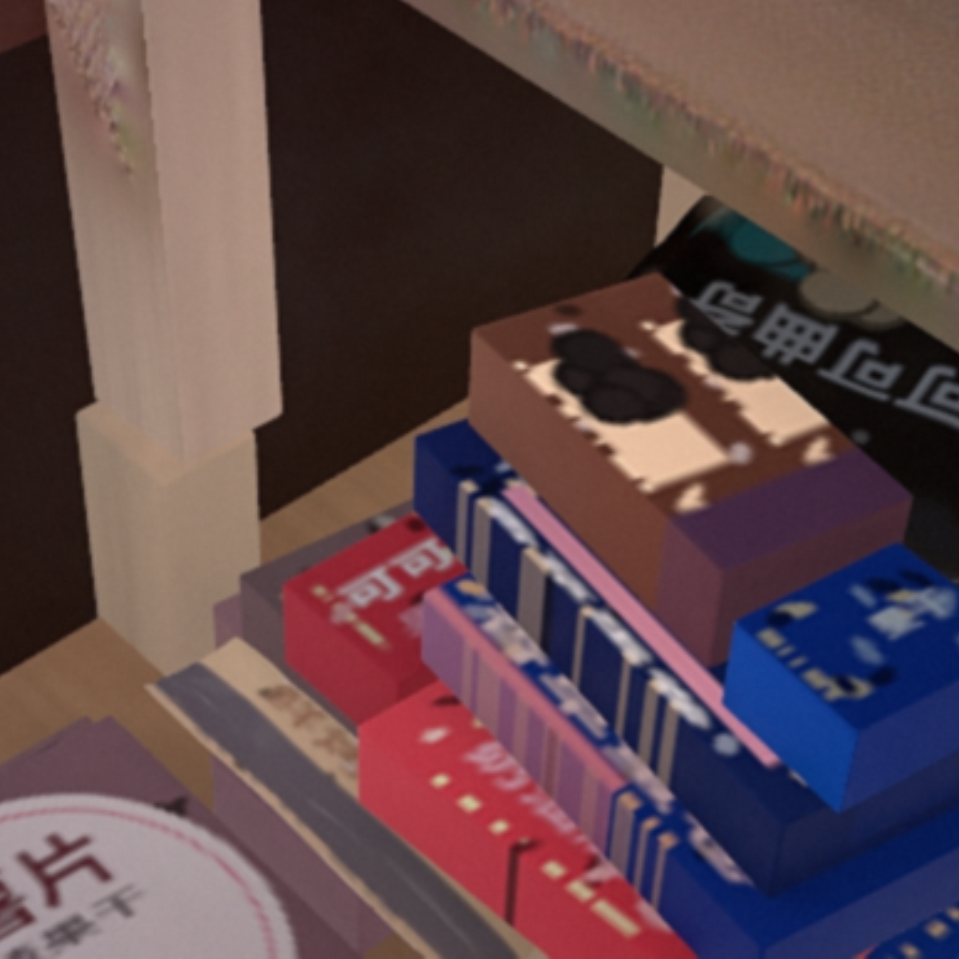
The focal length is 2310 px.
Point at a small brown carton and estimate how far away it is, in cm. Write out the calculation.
Pixel: (734, 529)
Edge pixels: (582, 537), (760, 364)
Apparent size = √((760 - 582)² + (537 - 364)²) = 248 px
Physical size ≈ 5.9 cm
Depth = focal length × physical size / apparent size = 2310 × 5.9 / 248 = 55.0 cm
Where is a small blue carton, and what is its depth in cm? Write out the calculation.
Pixel: (821, 667)
Edge pixels: (824, 577), (925, 765)
Apparent size = √((925 - 824)² + (765 - 577)²) = 213 px
Physical size ≈ 4.4 cm
Depth = focal length × physical size / apparent size = 2310 × 4.4 / 213 = 47.7 cm
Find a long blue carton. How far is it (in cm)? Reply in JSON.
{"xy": [670, 885], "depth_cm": 50.8}
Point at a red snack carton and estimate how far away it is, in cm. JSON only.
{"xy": [464, 806], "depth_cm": 54.9}
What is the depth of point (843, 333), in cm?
74.2
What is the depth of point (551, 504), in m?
0.553
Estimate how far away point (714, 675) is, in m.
0.509
